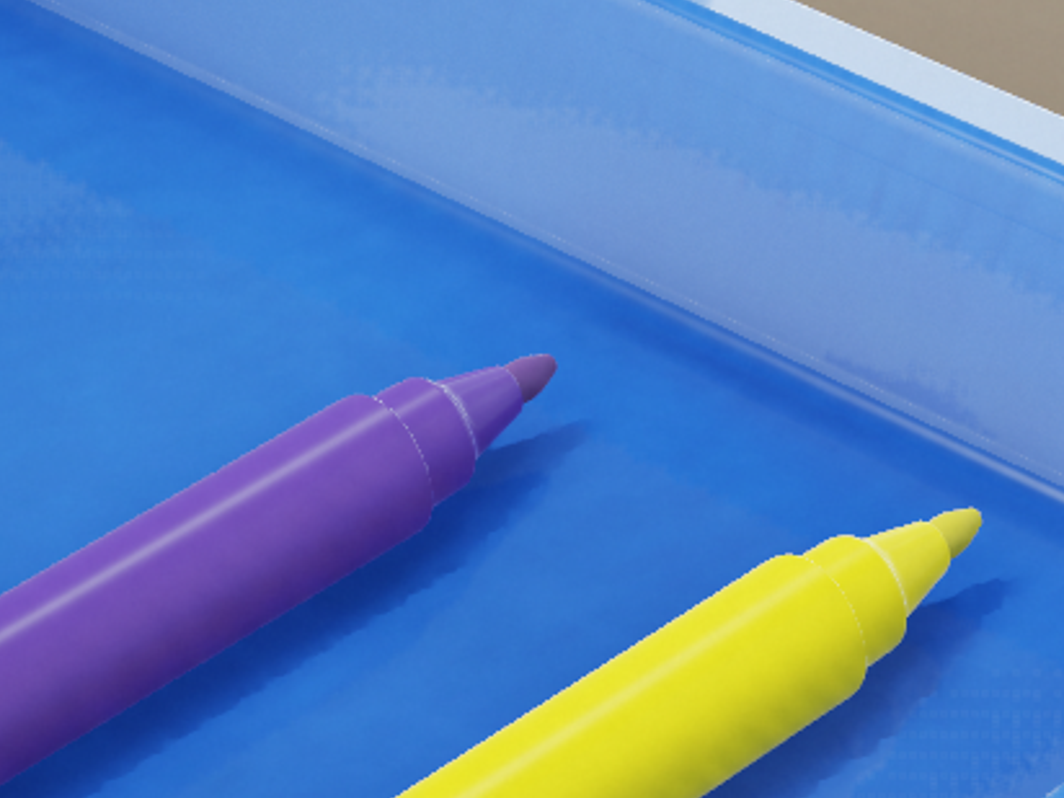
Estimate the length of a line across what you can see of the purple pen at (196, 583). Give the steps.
Actual size ≈ 1.5 cm
Edge pixels: (151, 509), (234, 645)
Apparent size = sqrt((234 - 151)^2 + (645 - 509)^2) = 159 px
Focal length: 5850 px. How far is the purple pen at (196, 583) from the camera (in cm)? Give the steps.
Depth = focal length * actual size / apparent size = 5850 * 1.5 / 159 = 55.2 cm
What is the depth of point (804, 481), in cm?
60.4
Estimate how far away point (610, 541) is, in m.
0.59
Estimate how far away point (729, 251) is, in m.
0.62
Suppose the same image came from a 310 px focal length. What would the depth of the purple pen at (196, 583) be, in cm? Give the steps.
Depth = focal length * actual size / apparent size = 310 * 1.5 / 159 = 2.9 cm
